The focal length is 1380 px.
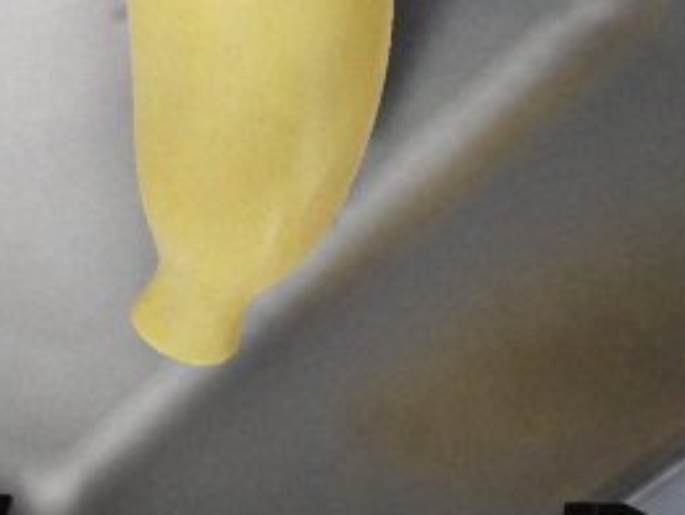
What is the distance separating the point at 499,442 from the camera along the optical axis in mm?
172

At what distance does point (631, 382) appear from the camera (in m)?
0.161

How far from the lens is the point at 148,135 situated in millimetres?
176

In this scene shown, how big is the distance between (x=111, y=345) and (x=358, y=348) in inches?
1.77

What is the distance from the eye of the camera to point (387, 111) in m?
0.203

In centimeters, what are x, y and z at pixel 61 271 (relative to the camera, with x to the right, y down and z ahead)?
(-4.4, 0.2, 21.7)

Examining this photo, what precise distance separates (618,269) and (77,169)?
0.272ft

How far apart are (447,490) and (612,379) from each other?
2.7cm

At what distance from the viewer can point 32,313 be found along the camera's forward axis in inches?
8.70

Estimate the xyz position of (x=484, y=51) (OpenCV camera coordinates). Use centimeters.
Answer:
(2.0, -2.9, 19.8)

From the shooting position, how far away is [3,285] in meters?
0.218

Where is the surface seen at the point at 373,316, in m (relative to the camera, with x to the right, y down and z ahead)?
(0.005, 0.009, 0.206)

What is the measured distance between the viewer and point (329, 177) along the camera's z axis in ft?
0.577

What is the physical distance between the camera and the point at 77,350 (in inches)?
8.88

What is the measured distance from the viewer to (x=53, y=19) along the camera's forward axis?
19.3 cm

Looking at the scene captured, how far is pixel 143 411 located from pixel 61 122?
55mm

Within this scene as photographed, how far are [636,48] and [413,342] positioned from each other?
51 millimetres

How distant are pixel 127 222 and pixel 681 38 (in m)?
0.086
